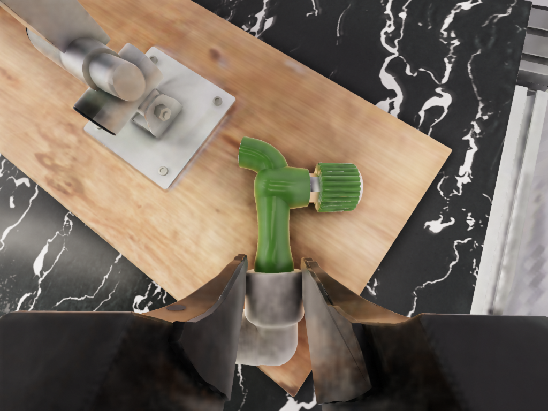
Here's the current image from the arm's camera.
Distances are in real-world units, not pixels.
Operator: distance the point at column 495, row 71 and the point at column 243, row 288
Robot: 280mm
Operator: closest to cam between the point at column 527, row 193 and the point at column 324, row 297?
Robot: The point at column 324, row 297
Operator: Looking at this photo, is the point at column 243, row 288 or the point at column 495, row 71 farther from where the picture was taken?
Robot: The point at column 495, row 71
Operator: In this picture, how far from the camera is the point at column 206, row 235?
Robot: 172mm
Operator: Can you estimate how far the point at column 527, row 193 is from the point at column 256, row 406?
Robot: 285mm
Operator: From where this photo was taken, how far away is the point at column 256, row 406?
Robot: 164mm
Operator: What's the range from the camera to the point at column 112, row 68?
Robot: 122mm
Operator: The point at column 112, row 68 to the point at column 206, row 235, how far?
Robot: 119mm
